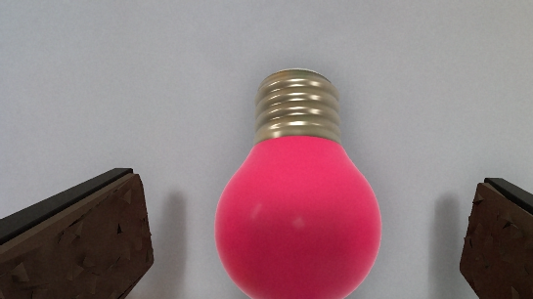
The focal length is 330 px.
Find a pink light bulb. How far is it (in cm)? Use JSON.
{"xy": [330, 215], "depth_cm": 6.8}
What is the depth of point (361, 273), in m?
0.076
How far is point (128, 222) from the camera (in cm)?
7.3
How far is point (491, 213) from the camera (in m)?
0.071
